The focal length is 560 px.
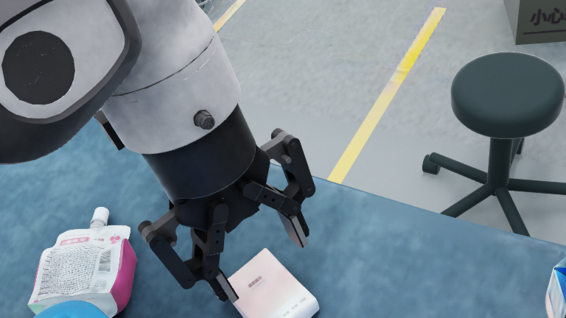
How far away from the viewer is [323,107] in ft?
5.87

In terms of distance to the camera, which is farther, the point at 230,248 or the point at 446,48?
the point at 446,48

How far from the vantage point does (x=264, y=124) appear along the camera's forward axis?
1792 mm

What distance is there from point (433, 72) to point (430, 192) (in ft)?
1.61

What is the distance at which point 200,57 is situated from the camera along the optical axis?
1.095ft

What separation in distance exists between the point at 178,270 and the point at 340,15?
1.83 metres

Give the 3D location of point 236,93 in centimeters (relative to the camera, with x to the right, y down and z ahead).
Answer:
(-3.0, -4.3, 36.8)

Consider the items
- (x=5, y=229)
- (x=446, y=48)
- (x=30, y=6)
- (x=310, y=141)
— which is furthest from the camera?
(x=446, y=48)

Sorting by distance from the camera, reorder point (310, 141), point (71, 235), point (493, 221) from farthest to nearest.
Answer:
1. point (310, 141)
2. point (493, 221)
3. point (71, 235)

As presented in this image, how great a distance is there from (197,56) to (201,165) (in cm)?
7.5

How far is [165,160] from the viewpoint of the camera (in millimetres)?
365

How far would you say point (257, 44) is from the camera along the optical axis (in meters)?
2.11

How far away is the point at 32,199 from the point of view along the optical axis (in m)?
0.67

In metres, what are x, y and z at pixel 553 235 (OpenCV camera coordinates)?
(0.630, 0.180, 1.315)

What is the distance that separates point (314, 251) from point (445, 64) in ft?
4.65

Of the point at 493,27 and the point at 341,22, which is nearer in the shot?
the point at 493,27

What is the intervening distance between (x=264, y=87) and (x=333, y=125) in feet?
1.07

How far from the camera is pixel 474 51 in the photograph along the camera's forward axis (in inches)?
71.61

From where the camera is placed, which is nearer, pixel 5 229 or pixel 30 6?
pixel 30 6

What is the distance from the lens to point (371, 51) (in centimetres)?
193.2

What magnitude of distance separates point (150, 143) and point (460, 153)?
52.03 inches

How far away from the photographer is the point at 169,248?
40.6cm

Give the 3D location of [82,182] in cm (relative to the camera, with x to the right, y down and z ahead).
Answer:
(-23.8, 2.8, 67.1)
